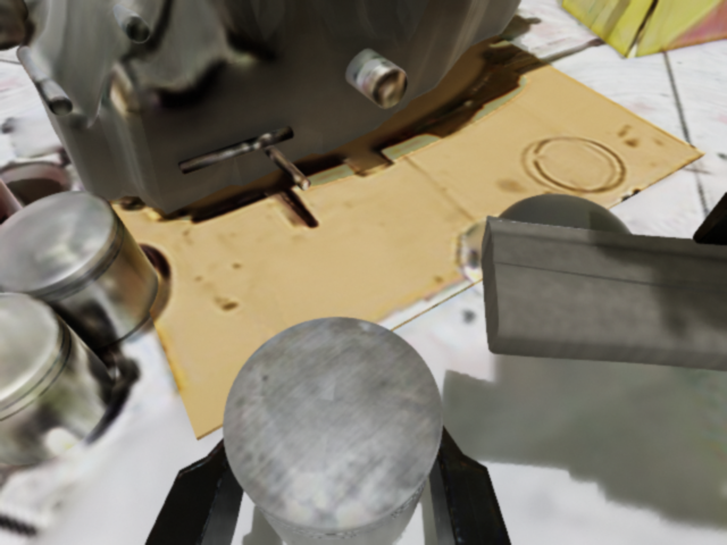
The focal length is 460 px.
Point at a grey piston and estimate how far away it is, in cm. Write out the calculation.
Location: (339, 424)
Endpoints: (222, 430), (442, 430)
Size in pixels = 442 - 222 = 220 px
Physical size: about 5.2 cm
Distance from the camera = focal length * physical size / size in pixels = 460 * 5.2 / 220 = 10.9 cm
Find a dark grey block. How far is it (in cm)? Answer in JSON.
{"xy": [624, 274], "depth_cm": 9.2}
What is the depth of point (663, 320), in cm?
8.7
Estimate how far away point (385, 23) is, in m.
0.263
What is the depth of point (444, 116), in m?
0.349
